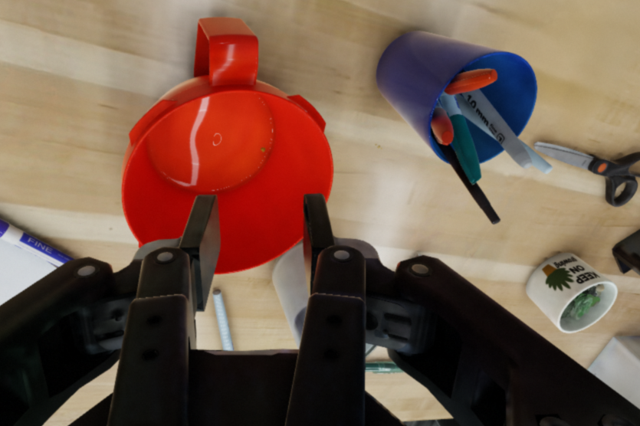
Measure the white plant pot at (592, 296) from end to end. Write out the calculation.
Actual size ≈ 9.6 cm
Opposite edges: (542, 262), (599, 319)
Apparent size = sqrt((599 - 542)^2 + (319 - 262)^2) = 81 px
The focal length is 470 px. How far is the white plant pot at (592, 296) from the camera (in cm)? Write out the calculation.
Distance from the camera = focal length * actual size / apparent size = 470 * 9.6 / 81 = 55.7 cm
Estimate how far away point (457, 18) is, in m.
0.384
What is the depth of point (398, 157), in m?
0.435
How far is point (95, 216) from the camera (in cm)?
37.6
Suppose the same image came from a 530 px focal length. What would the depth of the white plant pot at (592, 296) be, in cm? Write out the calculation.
Distance from the camera = focal length * actual size / apparent size = 530 * 9.6 / 81 = 62.8 cm
